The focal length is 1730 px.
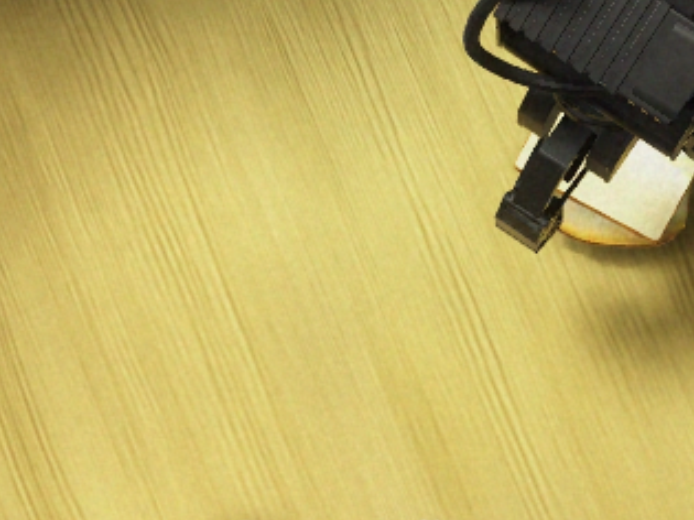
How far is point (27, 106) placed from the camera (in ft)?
3.51

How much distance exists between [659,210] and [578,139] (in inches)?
7.74

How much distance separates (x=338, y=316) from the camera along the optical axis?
1.04 meters

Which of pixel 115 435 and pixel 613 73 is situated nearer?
pixel 613 73

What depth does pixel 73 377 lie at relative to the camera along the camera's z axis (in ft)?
3.46

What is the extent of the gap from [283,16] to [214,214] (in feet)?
0.42

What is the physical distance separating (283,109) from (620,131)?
0.32m

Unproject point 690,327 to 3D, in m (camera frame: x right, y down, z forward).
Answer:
(0.203, 0.040, 1.017)

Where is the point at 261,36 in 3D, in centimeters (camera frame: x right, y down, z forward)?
(-5.2, -13.6, 105.6)

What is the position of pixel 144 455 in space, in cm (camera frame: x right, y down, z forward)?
(-12.2, 11.8, 104.8)

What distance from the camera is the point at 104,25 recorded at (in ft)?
3.50

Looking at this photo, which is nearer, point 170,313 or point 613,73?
point 613,73

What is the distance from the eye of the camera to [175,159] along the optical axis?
105.7 centimetres

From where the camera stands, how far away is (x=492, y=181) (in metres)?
1.03

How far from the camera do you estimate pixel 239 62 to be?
41.58 inches

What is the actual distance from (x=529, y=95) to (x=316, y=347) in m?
0.30

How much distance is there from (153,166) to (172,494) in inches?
7.84

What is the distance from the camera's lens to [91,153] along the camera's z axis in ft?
3.49

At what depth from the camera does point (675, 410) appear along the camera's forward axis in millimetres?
1015

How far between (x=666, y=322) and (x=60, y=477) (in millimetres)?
376
